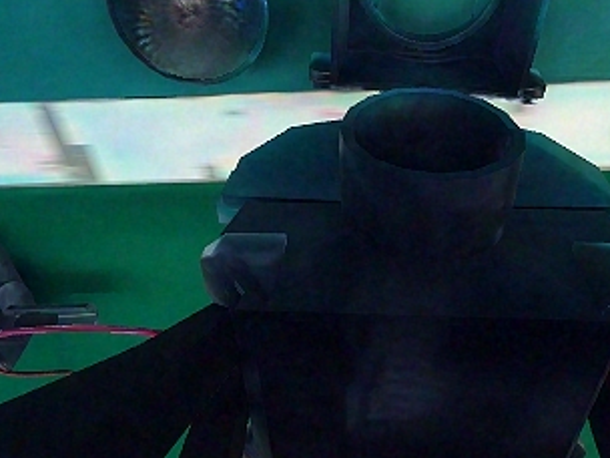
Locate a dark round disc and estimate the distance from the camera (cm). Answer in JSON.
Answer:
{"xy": [191, 29], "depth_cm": 17.5}

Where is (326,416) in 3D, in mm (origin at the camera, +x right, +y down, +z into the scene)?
(4, 30, 89)

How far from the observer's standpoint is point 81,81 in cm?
20.8

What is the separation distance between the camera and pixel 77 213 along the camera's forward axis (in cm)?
25.0

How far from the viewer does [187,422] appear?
6.8cm

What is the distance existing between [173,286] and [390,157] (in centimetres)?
19.5

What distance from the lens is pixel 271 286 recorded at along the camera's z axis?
7.6cm

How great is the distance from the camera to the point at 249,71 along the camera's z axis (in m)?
0.198

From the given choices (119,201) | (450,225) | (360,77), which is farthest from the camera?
(119,201)

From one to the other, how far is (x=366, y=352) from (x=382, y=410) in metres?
0.014

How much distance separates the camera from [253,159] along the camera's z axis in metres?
0.106

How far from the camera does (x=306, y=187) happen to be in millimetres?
97

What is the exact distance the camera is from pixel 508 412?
0.084 meters

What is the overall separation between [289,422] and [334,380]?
0.54 inches

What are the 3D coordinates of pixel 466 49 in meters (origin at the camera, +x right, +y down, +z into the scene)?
(0.056, -0.062, 0.181)

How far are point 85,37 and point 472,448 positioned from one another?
181 millimetres

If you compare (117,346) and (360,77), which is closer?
(360,77)

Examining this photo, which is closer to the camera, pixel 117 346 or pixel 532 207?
pixel 532 207
